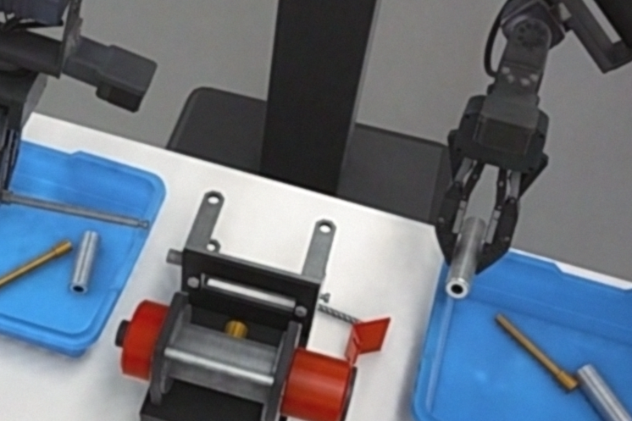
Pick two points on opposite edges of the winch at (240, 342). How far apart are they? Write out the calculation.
Physical size ≈ 20.5 cm
Endpoints: (132, 315), (357, 372)
Apparent size = √((357 − 132)² + (372 − 315)²) = 232 px
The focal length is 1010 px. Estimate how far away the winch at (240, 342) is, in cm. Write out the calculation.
Distance from the camera = focal length × physical size ÷ apparent size = 1010 × 20.5 ÷ 232 = 89.2 cm
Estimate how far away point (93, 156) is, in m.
1.165
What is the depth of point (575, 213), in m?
2.206
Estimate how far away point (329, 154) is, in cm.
176.7
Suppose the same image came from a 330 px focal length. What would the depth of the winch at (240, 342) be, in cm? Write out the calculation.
Distance from the camera = focal length × physical size ÷ apparent size = 330 × 20.5 ÷ 232 = 29.2 cm
